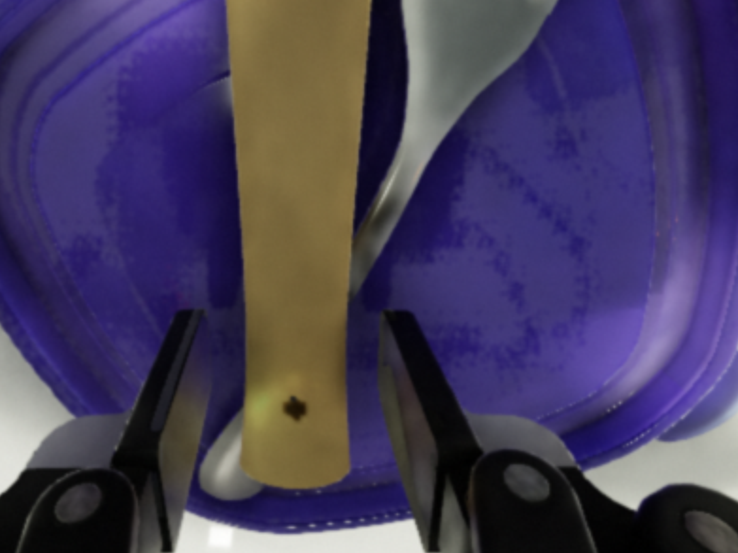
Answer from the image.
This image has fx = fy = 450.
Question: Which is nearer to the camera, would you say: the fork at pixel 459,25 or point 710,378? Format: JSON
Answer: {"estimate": "fork at pixel 459,25"}

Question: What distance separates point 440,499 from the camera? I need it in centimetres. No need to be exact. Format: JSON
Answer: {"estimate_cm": 7}

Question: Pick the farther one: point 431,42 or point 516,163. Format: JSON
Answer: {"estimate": "point 516,163"}

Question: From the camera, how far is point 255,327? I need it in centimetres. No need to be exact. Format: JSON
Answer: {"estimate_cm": 9}

